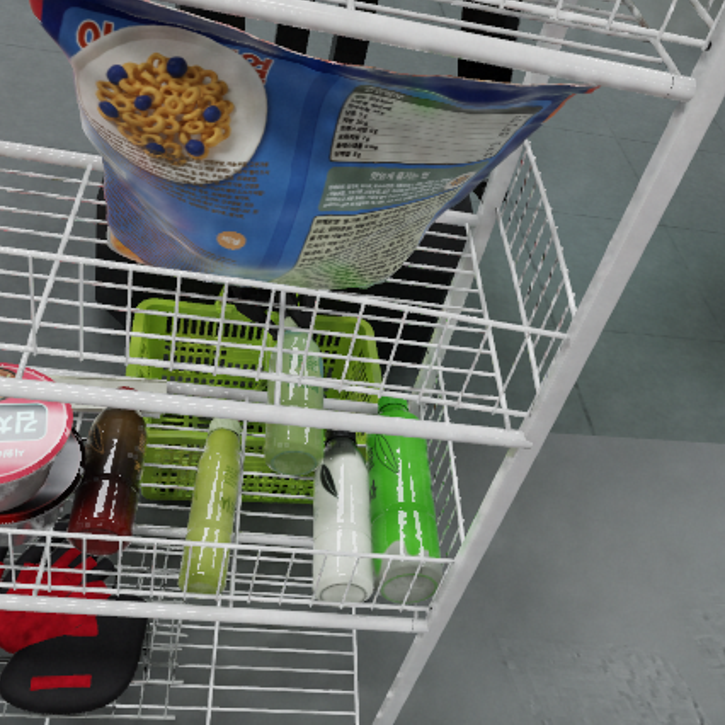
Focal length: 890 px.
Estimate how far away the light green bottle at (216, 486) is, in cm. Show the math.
Real span ≈ 4.0 cm
Opposite edges: (194, 483), (237, 489)
Span in pixels = √((237 − 194)² + (489 − 483)²) = 43 px
Depth = focal length × real span ÷ span in pixels = 890 × 4.0 ÷ 43 = 82.8 cm
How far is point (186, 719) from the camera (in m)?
1.05
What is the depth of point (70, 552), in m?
1.01
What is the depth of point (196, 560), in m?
0.75
